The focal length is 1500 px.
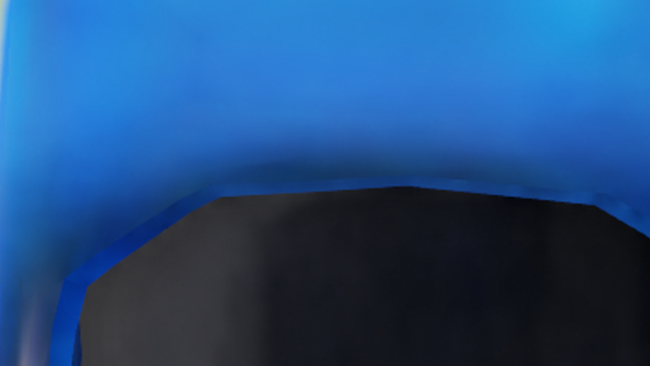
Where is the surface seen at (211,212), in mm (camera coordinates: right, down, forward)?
(-9, 2, 118)

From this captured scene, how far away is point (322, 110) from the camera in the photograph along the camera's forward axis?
84mm

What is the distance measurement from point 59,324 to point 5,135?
0.038ft

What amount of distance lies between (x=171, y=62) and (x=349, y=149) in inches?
0.44

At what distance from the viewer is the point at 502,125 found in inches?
3.29

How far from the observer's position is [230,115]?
8.4 centimetres

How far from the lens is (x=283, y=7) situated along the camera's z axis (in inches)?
3.34

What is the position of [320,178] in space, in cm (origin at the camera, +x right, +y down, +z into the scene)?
(0.0, 0.0, 8.3)

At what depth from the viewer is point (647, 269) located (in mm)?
118

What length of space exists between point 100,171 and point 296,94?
0.012 m

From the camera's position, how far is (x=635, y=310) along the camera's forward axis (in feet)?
0.387

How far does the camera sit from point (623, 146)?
83mm

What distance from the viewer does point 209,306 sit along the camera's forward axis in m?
0.119

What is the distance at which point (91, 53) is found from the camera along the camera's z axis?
8.4cm

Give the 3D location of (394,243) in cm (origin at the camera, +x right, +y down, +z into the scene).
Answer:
(0.5, 0.5, 11.8)
